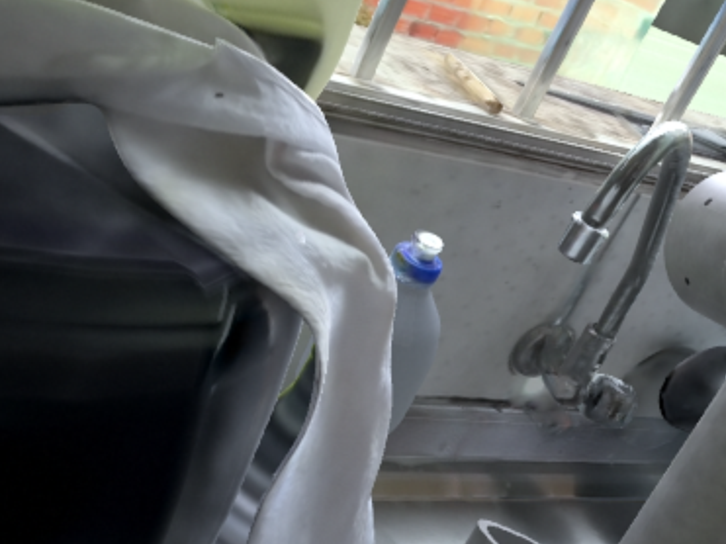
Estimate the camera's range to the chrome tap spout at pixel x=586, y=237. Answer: 583 mm
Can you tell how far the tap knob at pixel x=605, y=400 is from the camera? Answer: 771 mm
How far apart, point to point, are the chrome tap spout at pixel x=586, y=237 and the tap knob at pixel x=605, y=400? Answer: 223 mm
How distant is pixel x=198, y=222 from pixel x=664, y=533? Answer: 177 mm
